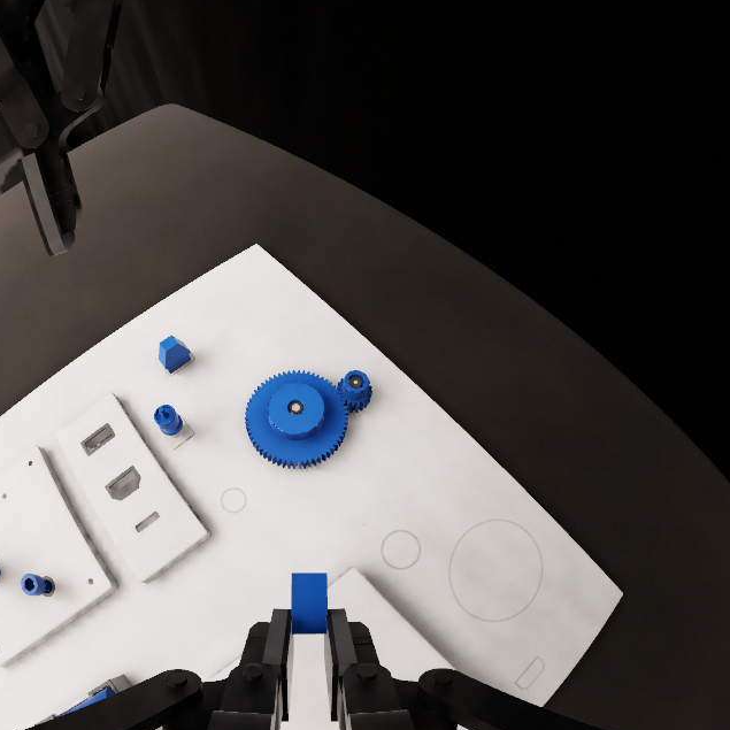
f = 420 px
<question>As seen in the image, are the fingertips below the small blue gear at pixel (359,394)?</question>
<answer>Yes.</answer>
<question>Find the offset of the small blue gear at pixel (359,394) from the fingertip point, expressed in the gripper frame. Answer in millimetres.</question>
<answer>30 mm to the right, 86 mm up and 122 mm forward.</answer>
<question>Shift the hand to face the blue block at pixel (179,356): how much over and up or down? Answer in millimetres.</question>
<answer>Adjust 84 mm to the left and 111 mm up.</answer>
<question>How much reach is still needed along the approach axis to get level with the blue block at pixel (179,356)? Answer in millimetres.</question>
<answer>Approx. 140 mm.</answer>
